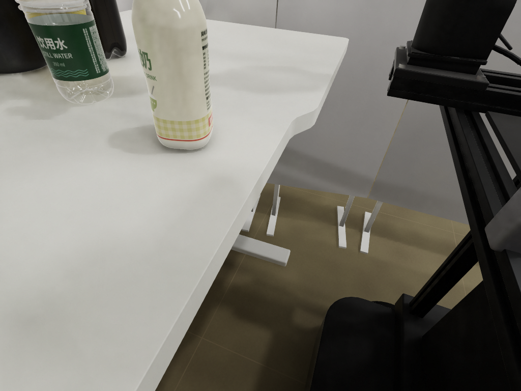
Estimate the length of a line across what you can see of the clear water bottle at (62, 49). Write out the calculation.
Real size ~ 6.0 cm
Edge pixels: (43, 56), (99, 37)
Apparent size = sqrt((99 - 43)**2 + (56 - 37)**2) = 59 px
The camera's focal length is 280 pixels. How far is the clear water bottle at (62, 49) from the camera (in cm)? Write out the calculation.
Distance = focal length * real size / apparent size = 280 * 6.0 / 59 = 28.5 cm
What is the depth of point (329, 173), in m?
1.023
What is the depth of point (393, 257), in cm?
110.7
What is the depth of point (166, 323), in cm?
14.6
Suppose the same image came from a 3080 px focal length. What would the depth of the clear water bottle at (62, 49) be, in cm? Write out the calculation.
Distance = focal length * real size / apparent size = 3080 * 6.0 / 59 = 313.2 cm
